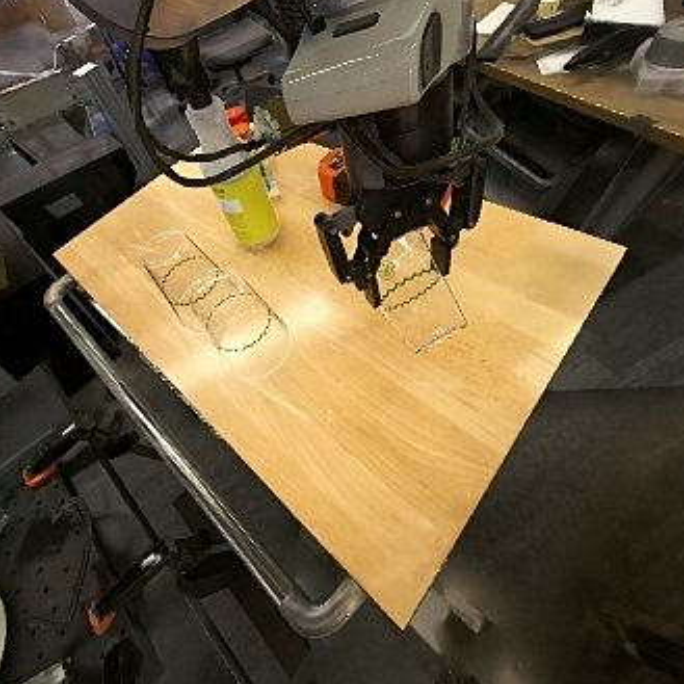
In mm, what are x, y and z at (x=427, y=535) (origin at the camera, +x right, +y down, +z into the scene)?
(67, 160, 285)

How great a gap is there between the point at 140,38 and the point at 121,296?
0.412m

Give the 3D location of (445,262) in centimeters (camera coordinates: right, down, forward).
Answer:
(9.4, -7.6, 31.0)

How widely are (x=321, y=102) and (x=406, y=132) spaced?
68mm

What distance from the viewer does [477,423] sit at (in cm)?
32.2

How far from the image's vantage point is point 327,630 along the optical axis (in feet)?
0.917

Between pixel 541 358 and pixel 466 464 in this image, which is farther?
pixel 541 358

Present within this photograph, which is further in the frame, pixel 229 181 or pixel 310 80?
pixel 229 181

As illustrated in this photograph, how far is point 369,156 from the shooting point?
0.196m

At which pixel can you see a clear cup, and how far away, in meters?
(221, 294), 0.289 meters

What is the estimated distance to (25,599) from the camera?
0.350 m

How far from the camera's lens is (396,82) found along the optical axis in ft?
0.417

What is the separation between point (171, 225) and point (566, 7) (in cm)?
145.6

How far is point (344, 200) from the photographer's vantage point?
464mm

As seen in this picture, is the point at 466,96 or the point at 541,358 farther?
the point at 541,358

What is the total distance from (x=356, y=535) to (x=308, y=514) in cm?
4.5

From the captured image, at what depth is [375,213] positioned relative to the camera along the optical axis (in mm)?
241

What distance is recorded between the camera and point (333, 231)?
236mm
